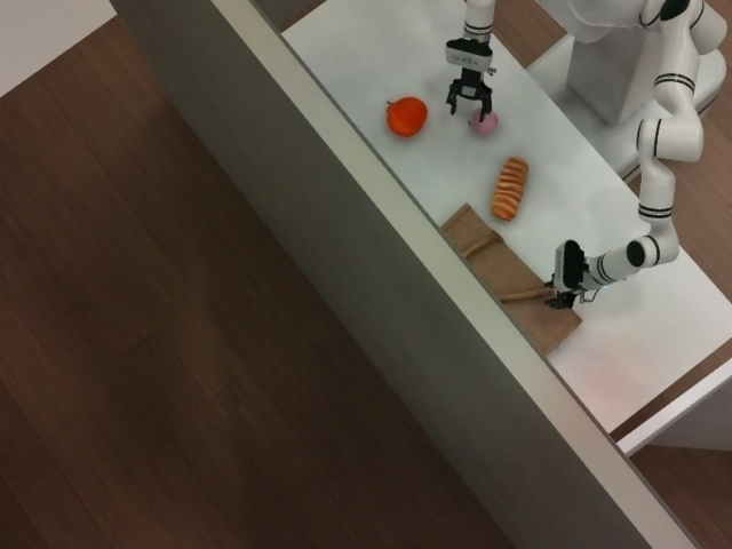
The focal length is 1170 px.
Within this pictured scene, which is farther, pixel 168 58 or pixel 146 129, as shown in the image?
pixel 146 129

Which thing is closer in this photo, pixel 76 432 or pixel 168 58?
pixel 168 58

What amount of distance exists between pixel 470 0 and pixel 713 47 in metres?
0.498

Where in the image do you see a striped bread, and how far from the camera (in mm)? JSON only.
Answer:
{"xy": [508, 190], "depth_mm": 2602}

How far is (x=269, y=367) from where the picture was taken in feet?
10.961

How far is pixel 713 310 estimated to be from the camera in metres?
2.534

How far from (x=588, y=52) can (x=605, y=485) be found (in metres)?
1.971

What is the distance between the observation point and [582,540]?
1.549 meters

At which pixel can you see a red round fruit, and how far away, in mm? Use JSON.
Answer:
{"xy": [407, 112], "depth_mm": 2650}

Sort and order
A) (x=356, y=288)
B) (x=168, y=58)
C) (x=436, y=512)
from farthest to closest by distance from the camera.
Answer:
(x=436, y=512), (x=168, y=58), (x=356, y=288)

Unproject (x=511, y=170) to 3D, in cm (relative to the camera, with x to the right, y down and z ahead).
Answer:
(32.5, -23.1, 260.8)

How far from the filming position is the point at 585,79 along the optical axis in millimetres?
3029

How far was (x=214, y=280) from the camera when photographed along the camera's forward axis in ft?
11.219

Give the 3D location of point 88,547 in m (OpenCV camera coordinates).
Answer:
(-0.771, 0.759, 3.256)

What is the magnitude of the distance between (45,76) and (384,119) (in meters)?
1.414

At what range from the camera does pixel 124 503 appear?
3.278 meters

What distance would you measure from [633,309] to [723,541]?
0.931 m

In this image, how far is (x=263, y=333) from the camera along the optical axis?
3.368 meters

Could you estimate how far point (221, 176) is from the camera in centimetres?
350.0
